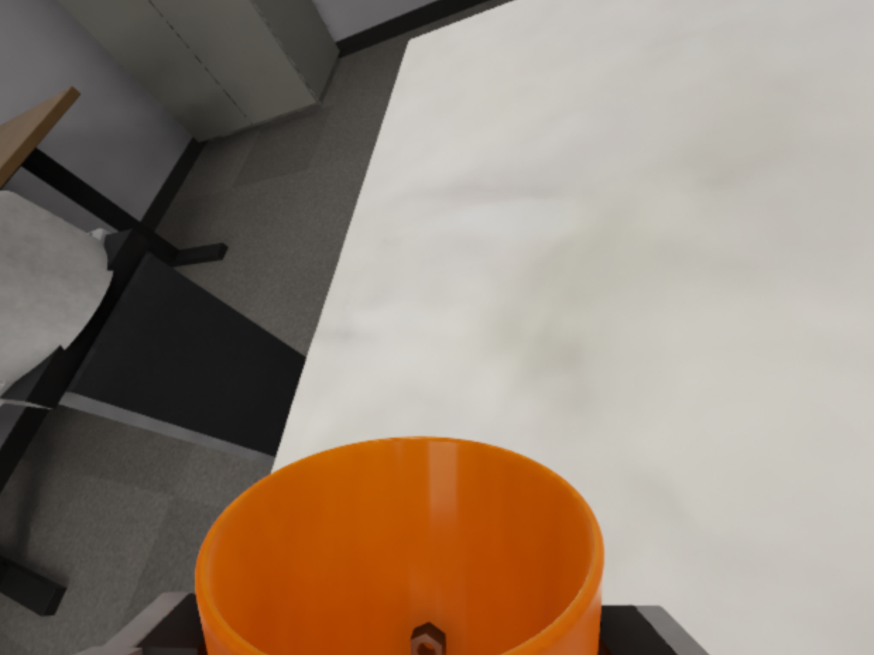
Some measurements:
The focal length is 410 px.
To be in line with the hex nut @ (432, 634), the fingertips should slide 0.5 cm right.
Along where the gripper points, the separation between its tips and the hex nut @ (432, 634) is 2.2 cm.
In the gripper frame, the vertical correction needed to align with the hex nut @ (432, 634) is 1.4 cm down.
